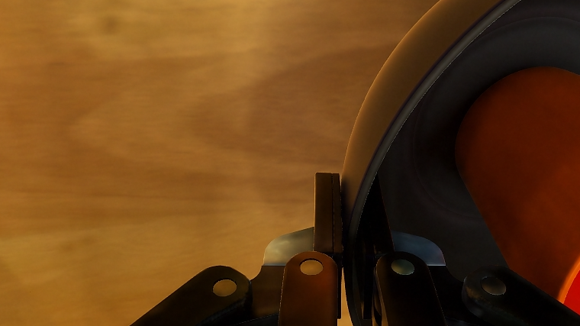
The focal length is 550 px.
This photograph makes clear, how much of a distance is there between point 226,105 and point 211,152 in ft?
0.075

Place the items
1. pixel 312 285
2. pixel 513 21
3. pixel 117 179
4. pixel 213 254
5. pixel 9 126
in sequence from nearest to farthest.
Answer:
pixel 312 285 < pixel 513 21 < pixel 9 126 < pixel 117 179 < pixel 213 254

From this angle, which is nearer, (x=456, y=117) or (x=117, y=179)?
(x=456, y=117)

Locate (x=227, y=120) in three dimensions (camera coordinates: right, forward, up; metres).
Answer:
(-0.026, 0.233, 0.018)

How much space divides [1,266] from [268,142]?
0.423 ft

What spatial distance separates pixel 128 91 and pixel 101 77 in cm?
1.1

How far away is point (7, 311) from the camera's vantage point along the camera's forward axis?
0.864ft

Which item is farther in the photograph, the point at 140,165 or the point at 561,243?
the point at 140,165

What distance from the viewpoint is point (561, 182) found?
0.141m

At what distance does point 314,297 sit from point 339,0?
13.6 centimetres

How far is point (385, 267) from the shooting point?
0.122 meters

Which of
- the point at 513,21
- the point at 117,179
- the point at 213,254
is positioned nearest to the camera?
the point at 513,21

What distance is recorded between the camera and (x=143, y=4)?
203 mm

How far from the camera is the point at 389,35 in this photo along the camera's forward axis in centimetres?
22.6

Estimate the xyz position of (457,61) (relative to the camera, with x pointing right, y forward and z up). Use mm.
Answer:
(58, 189, 35)

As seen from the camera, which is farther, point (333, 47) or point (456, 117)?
point (333, 47)

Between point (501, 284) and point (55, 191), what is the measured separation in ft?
0.612

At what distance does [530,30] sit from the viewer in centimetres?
18.8

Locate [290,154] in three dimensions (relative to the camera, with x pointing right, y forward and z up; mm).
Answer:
(0, 247, 4)

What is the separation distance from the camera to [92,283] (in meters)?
0.264

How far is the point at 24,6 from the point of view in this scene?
196 mm

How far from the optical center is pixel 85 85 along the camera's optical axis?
0.705ft

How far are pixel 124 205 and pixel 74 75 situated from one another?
0.062 m
